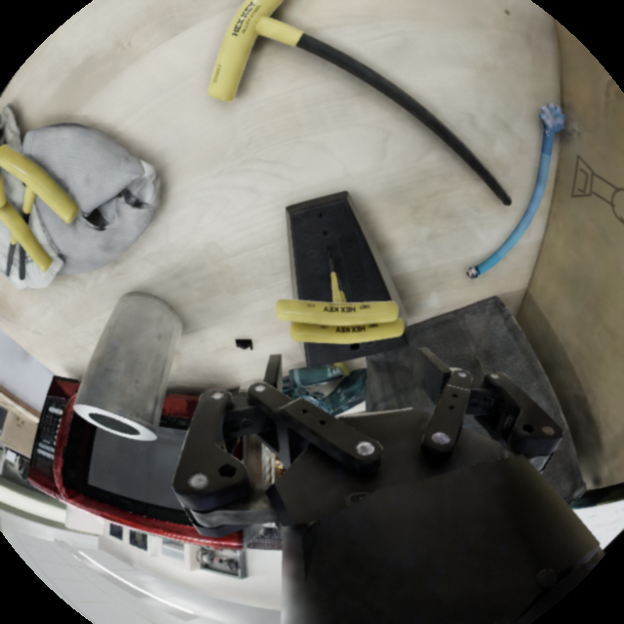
<question>Tell which is farther away: the grey cloth near 114,181 or point 518,413.</question>
<answer>the grey cloth near 114,181</answer>
<question>How far is the yellow hex key near 31,248 from where the picture was taken? (Unit: cm)</question>
<answer>about 15.4 cm</answer>
<question>For the silver metal cylinder near 144,324 and point 286,193, how much farther from the camera is the first? (Unit: cm)</question>
<answer>about 4.2 cm</answer>
<question>What's nearer the camera in this picture, point 468,336 or point 105,222?</question>
<answer>point 105,222</answer>
<question>Which is farther out, point 78,338 or point 348,243?</question>
<answer>point 78,338</answer>
<question>camera to point 401,313 distance pls
(Unit: cm)</question>
<answer>about 30.2 cm</answer>
